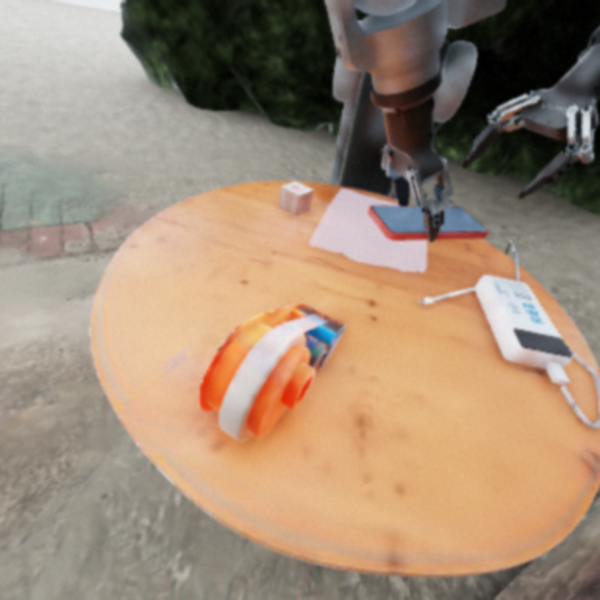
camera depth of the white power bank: 0.388 metres
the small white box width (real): 0.058 metres
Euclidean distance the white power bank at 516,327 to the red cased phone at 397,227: 0.194 metres
